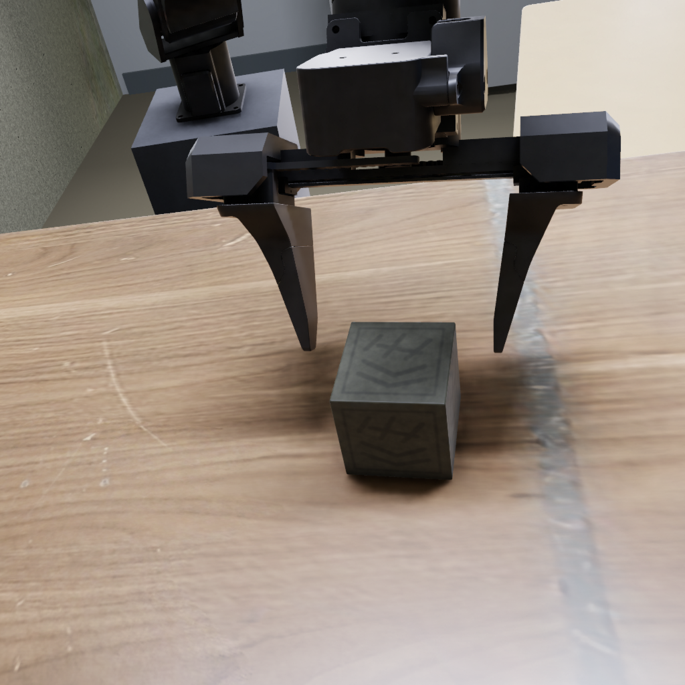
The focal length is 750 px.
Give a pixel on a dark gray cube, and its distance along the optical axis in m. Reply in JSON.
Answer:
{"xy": [411, 373], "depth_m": 0.343}

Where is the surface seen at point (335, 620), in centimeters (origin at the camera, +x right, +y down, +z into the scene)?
(-0.3, 11.6, 31.4)

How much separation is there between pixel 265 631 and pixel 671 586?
166 millimetres

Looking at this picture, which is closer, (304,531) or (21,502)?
(304,531)

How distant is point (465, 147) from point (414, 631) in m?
0.206

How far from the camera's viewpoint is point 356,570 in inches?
13.00

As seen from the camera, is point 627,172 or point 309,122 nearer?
point 309,122

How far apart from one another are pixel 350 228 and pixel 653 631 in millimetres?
336

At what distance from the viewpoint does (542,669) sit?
28.6cm

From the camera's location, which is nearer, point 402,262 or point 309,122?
point 309,122

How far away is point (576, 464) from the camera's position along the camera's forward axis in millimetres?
355

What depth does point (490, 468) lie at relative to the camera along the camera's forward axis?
1.183ft

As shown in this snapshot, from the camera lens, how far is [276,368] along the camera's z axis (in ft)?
1.440

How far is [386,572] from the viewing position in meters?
0.327

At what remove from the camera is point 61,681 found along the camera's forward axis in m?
0.312

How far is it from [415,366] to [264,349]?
0.441 ft

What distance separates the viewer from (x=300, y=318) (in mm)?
357

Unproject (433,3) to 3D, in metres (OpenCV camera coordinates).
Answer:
(0.038, -0.140, 0.312)
